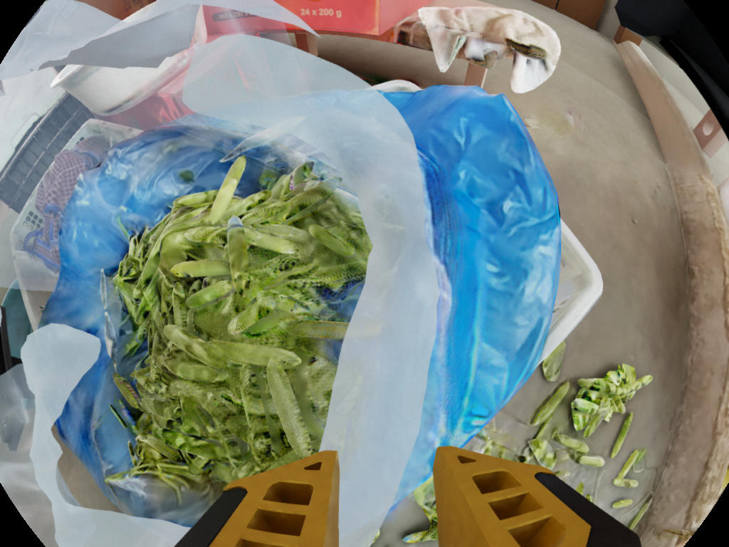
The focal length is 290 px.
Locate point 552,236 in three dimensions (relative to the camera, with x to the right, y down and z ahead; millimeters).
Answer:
(146, -28, 191)

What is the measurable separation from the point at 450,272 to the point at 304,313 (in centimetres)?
9.6

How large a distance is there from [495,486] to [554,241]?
0.627ft

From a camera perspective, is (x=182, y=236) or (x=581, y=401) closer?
(x=182, y=236)

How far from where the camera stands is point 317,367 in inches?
7.24

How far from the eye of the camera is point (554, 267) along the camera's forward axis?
0.621 ft

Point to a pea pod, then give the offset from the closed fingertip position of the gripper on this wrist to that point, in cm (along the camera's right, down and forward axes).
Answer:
(236, 231), offset (-9.7, -8.9, 10.7)

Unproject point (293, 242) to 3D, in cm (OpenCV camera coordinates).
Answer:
(-5.8, -2.5, 22.9)

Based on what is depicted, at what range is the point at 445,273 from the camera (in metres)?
0.18

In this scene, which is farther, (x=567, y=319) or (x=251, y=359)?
(x=567, y=319)

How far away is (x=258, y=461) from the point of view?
0.15m

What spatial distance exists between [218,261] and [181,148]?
17.4 centimetres

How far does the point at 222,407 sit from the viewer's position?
0.17 meters

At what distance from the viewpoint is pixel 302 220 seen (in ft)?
0.80

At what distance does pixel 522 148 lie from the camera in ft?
0.61

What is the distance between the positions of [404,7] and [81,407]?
1.970 feet

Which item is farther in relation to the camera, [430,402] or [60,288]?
[60,288]

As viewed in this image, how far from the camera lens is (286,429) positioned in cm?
14.3
